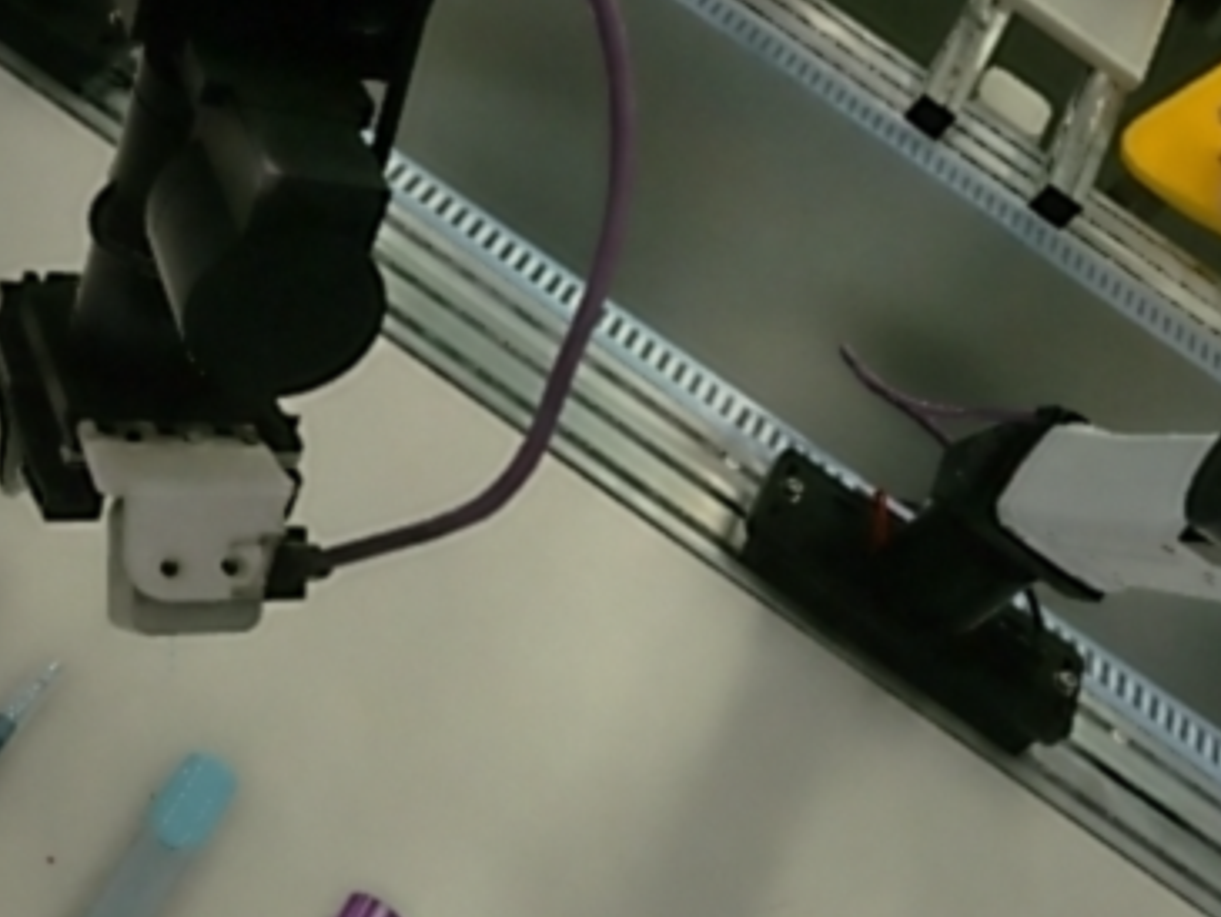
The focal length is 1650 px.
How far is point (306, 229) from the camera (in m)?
0.424
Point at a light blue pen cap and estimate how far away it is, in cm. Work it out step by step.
Pixel: (192, 801)
Opposite edges: (164, 845), (220, 760)
Size in pixels = √((220 − 164)² + (845 − 760)²) = 102 px
Actual size ≈ 4.2 cm
Distance = focal length × actual size ÷ size in pixels = 1650 × 4.2 ÷ 102 = 67.9 cm
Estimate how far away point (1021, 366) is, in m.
1.081
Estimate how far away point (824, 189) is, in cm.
111.1
